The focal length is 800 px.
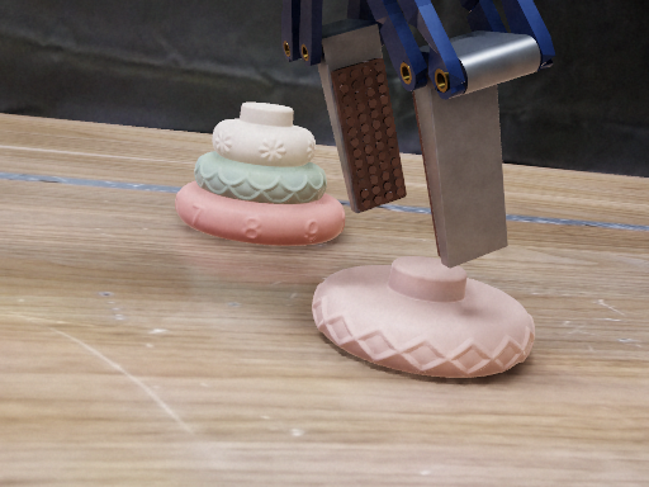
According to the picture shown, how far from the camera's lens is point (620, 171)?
2.710 feet

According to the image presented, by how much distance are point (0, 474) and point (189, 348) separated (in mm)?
84

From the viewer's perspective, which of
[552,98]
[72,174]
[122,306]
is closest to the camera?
[122,306]

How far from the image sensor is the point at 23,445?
0.180 metres

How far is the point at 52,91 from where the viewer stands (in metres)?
0.699

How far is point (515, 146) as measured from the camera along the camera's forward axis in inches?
31.35

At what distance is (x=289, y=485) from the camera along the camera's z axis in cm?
17.8

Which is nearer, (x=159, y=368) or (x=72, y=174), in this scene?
(x=159, y=368)

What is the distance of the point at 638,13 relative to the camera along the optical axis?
0.775m

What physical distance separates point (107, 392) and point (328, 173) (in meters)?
0.406

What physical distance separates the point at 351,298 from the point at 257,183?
13.1 centimetres

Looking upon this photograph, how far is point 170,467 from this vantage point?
0.179m

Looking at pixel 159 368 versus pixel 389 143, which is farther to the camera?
pixel 389 143

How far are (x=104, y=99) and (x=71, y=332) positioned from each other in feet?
1.648

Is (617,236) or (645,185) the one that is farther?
(645,185)

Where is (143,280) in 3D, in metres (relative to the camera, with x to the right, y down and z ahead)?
(-0.068, 0.014, 0.303)

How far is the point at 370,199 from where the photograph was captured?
0.982ft

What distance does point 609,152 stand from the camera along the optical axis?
2.683ft

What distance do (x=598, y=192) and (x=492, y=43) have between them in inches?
20.26

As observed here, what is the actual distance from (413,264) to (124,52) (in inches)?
19.91

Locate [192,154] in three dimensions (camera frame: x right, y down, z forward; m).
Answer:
(-0.101, -0.068, 0.608)

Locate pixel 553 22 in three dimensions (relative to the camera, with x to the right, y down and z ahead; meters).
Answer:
(0.218, -0.210, 0.762)

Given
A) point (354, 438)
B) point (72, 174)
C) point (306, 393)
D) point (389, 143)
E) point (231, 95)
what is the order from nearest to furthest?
point (354, 438)
point (306, 393)
point (389, 143)
point (72, 174)
point (231, 95)
